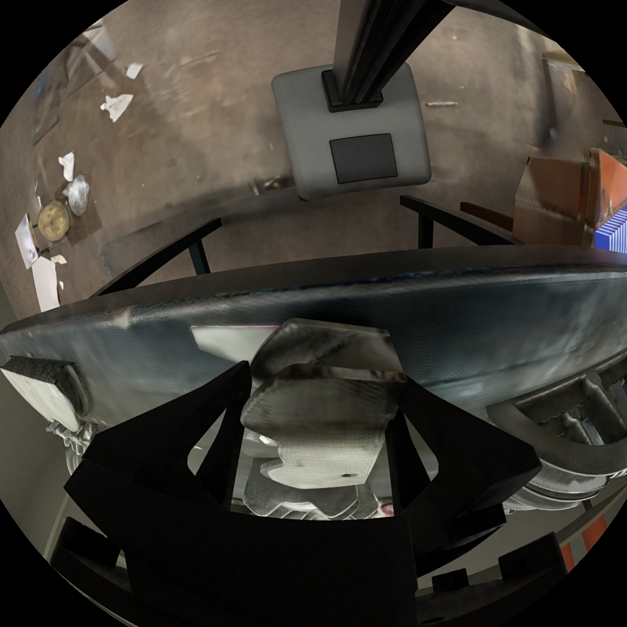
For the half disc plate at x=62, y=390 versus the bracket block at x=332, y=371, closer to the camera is the bracket block.
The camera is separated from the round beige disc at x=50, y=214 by thirty-one inches.
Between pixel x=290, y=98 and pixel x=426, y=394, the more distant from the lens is pixel x=290, y=98.
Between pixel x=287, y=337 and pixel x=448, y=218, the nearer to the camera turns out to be pixel x=287, y=337.
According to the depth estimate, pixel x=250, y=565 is one inch from the camera.
